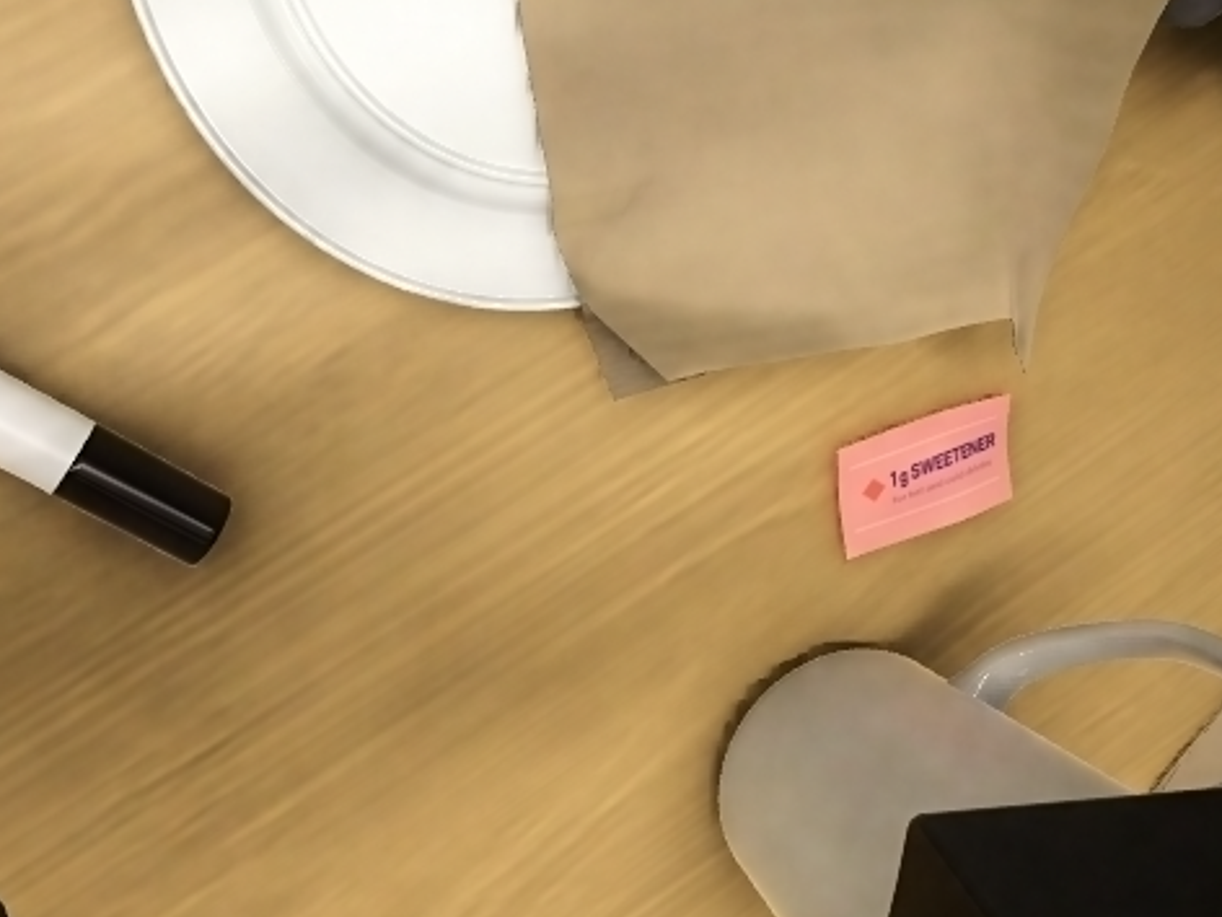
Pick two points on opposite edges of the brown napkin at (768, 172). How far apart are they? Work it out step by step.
Physical size: about 13.6 cm
Edge pixels: (551, 186), (1105, 151)
Apparent size = sqrt((1105 - 551)^2 + (186 - 151)^2) = 555 px
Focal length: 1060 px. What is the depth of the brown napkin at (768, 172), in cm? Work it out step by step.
Depth = focal length * physical size / apparent size = 1060 * 13.6 / 555 = 26.0 cm
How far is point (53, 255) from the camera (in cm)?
23.4
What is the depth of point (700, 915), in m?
0.320
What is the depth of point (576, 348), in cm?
27.1
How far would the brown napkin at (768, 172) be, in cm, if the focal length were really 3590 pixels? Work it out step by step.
Depth = focal length * physical size / apparent size = 3590 * 13.6 / 555 = 88.0 cm
